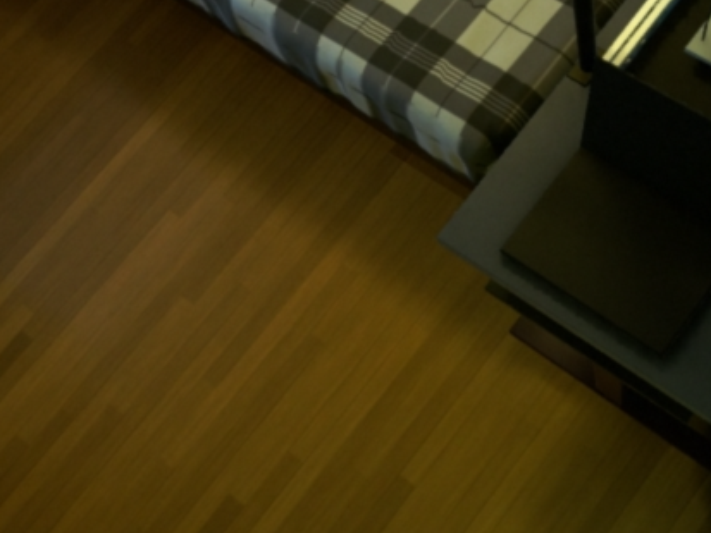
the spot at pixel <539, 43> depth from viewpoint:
2.51m
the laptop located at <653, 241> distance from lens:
1.97m
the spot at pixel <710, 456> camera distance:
2.59m
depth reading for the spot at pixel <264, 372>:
3.05m
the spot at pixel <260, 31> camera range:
2.86m
